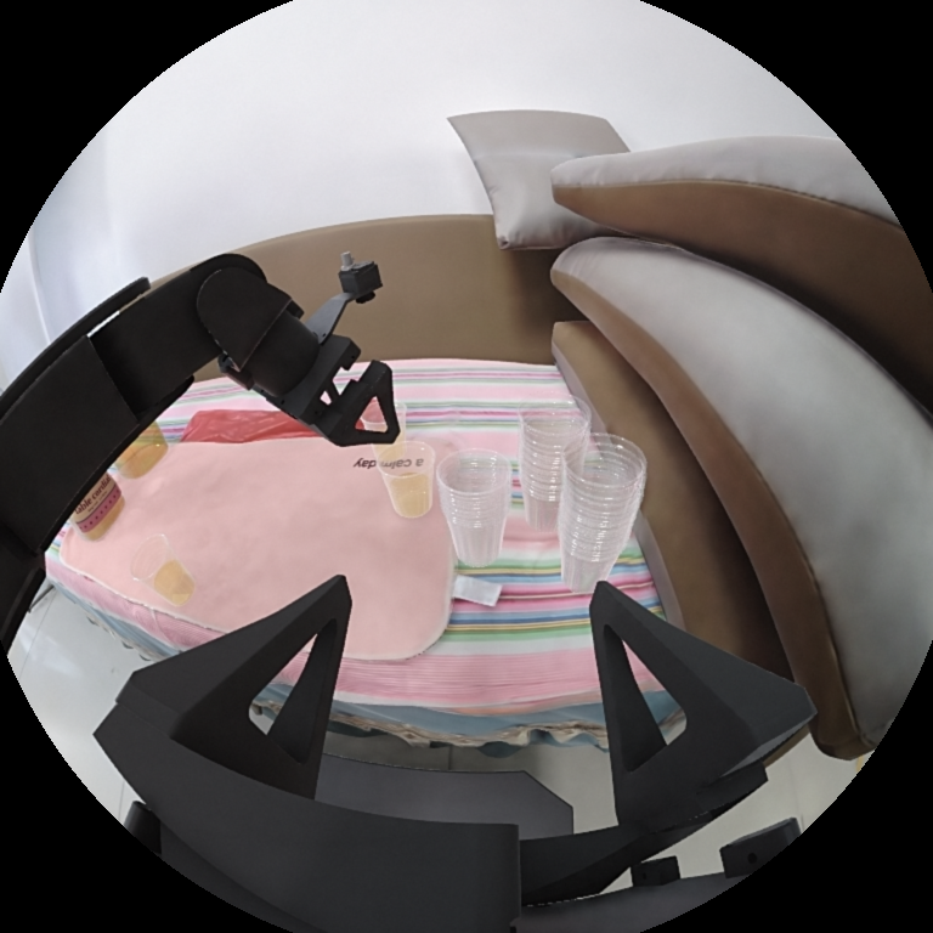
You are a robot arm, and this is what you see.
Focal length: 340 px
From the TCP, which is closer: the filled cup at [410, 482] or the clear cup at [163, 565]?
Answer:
the filled cup
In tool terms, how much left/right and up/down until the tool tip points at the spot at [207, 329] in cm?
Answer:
left by 14.8 centimeters, up by 9.3 centimeters
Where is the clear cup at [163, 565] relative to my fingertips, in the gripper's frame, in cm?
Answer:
left by 32.7 centimeters, down by 11.8 centimeters, forward by 10.0 centimeters
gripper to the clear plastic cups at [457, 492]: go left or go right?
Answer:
left
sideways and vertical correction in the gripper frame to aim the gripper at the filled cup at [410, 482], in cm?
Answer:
left by 6.7 centimeters, down by 8.0 centimeters
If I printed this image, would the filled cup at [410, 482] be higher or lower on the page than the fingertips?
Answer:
higher
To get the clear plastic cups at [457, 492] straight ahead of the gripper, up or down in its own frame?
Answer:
down
